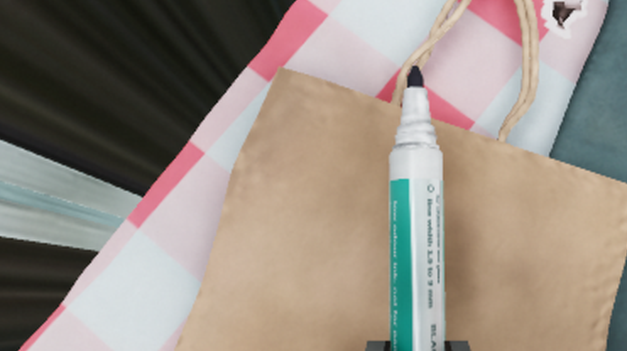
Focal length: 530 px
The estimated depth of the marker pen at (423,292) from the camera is 14.2 centimetres.
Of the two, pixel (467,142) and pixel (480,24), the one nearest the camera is pixel (467,142).
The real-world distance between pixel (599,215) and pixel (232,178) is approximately 13.9 centimetres.
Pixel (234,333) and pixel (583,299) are 13.1 centimetres apart.
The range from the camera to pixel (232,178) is 21.1 centimetres.
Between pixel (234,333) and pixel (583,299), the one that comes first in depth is pixel (583,299).
